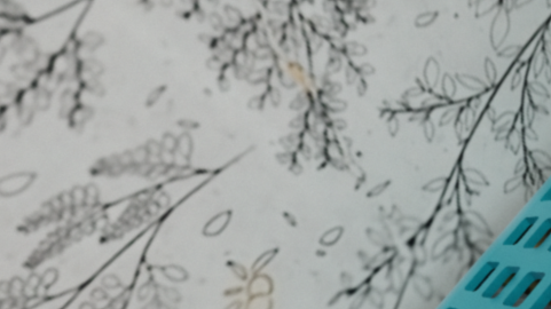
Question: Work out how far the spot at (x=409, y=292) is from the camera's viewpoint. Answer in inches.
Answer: 6.8

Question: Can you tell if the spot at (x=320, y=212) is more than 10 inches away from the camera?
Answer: No

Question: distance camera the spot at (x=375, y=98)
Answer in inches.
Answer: 6.7

